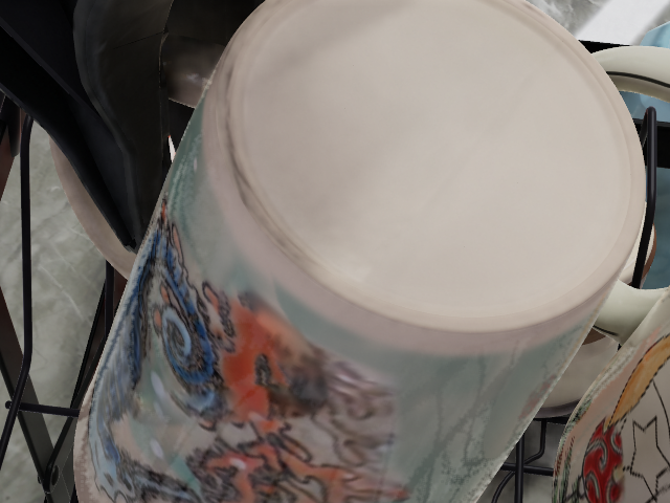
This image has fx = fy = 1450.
sensor-to-surface at [201, 43] distance	11 inches
camera range to the surface at [311, 205]	9 inches
the surface at [434, 400] distance to camera	9 inches
which farther the surface at [573, 197] or the surface at [662, 72]	the surface at [662, 72]
camera depth of the surface at [235, 346]	9 inches
